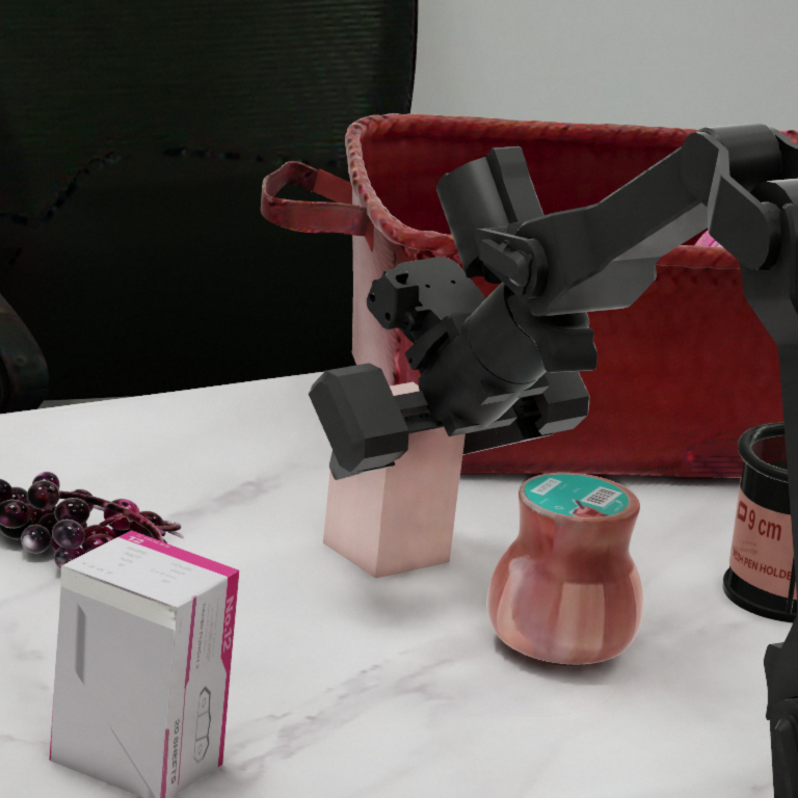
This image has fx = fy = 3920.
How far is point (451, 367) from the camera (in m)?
2.390
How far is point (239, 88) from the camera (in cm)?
334.3
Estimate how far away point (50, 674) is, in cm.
232.0
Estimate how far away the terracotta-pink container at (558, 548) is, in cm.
243.7
